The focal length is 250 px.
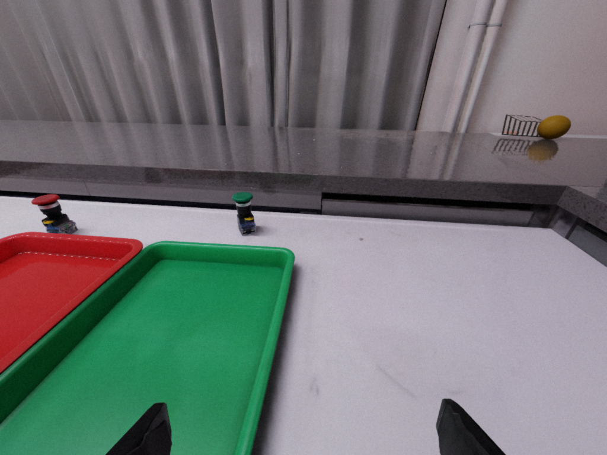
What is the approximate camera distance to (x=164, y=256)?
41.3cm

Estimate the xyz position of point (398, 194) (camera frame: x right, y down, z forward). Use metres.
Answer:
(0.193, -0.068, 0.508)

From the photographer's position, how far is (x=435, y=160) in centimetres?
60.8

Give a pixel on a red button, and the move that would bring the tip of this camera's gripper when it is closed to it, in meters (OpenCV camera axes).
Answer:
(45,205), offset (-0.465, -0.110, 0.357)

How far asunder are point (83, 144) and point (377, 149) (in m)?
0.874

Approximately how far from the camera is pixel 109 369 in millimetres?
256

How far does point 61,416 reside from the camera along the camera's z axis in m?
0.220

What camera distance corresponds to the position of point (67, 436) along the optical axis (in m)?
0.208

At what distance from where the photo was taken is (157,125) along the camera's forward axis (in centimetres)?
108.2

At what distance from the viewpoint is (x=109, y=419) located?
0.219 meters

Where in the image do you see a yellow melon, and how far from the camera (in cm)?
(546, 127), 81.6 cm

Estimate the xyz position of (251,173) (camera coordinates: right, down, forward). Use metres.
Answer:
(-0.110, -0.114, 0.526)

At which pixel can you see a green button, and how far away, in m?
[245, 205], 0.458 m

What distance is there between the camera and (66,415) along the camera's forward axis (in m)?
0.221

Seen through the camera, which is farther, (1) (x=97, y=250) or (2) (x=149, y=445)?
(1) (x=97, y=250)

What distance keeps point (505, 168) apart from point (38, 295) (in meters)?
0.870

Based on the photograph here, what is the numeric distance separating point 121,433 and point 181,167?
0.465 metres

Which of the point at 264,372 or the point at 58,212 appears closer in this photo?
the point at 264,372

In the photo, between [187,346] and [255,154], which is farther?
[255,154]

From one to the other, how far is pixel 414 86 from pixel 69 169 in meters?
1.104
